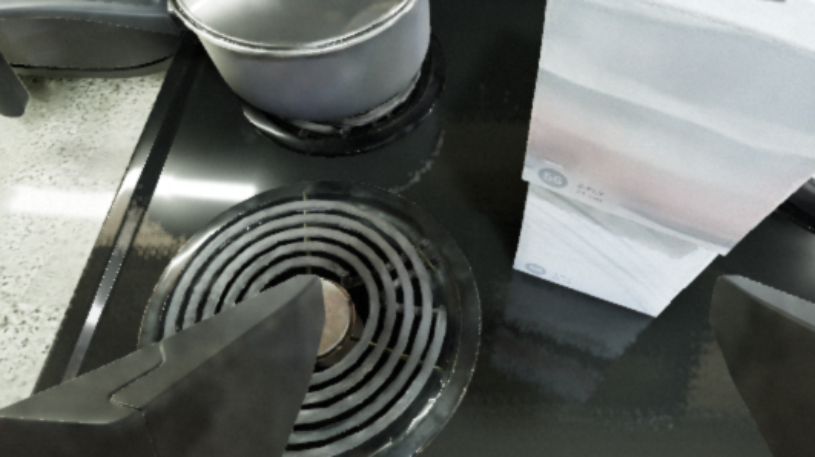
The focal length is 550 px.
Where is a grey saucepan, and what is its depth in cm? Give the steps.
Location: (266, 88)
Edges: (228, 85), (429, 41)
Size in the image = sqrt((429 - 228)^2 + (85 - 41)^2) = 206 px
True size ≈ 16.0 cm
Depth = focal length * true size / size in the image = 550 * 16.0 / 206 = 42.7 cm
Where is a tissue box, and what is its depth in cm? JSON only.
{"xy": [692, 131], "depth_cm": 20.6}
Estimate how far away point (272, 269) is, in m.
0.39
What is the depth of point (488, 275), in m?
0.41
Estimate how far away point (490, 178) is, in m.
0.45
